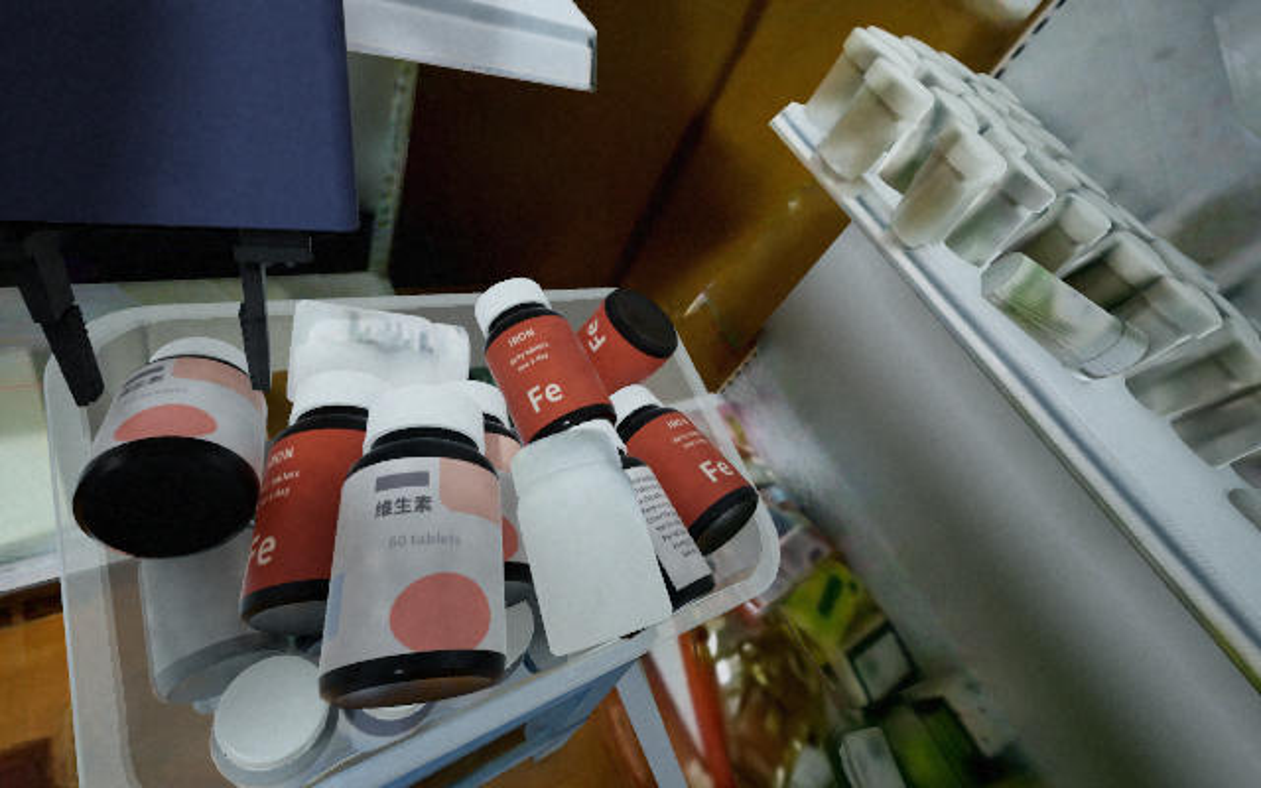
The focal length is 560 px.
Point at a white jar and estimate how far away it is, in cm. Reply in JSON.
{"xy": [586, 591], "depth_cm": 22.4}
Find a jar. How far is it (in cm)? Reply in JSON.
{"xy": [1076, 318], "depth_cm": 37.0}
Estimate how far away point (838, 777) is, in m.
0.686
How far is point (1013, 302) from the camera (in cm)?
38.5
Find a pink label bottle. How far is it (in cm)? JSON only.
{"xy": [164, 499], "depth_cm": 22.1}
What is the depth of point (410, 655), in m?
0.167
